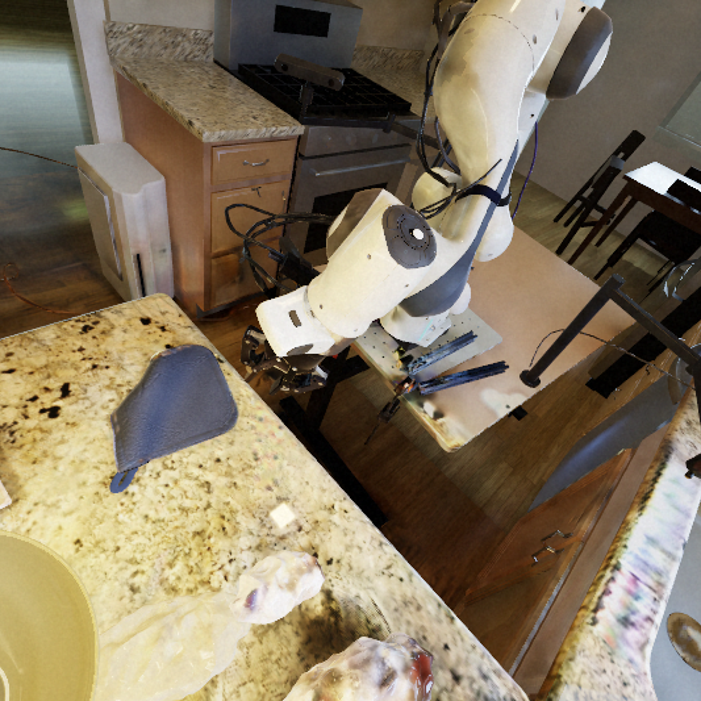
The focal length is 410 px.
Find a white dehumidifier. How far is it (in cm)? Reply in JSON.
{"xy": [134, 234], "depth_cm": 162.3}
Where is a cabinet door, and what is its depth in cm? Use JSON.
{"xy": [550, 517], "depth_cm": 132.1}
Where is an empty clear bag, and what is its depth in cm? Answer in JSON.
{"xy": [195, 650], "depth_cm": 42.8}
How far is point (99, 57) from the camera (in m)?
1.556
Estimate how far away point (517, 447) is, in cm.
200.9
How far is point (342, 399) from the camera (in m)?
1.934
